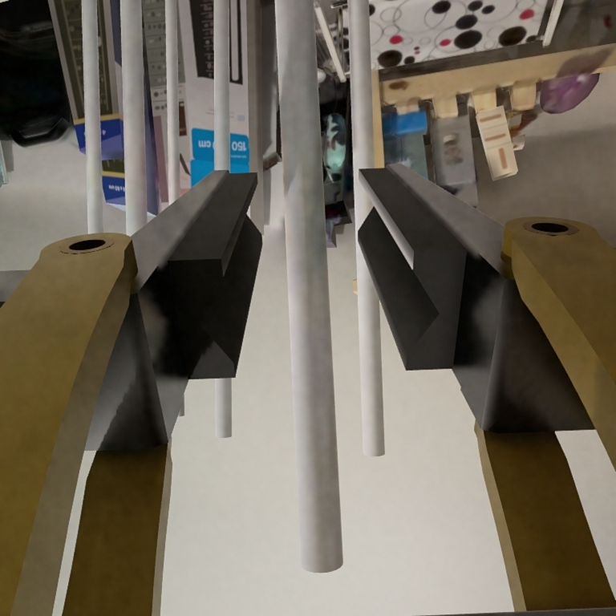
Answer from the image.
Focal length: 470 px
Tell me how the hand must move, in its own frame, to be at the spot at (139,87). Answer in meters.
It's 0.095 m to the left, 0.027 m up and 0.177 m forward.
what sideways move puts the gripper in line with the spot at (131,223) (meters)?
Maybe 0.098 m to the left.
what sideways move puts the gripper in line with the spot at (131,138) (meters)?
Maybe 0.099 m to the left.
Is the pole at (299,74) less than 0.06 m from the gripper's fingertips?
Yes.
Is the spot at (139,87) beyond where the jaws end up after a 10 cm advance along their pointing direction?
Yes.
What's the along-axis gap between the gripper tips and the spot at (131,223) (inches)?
5.4 in forward.
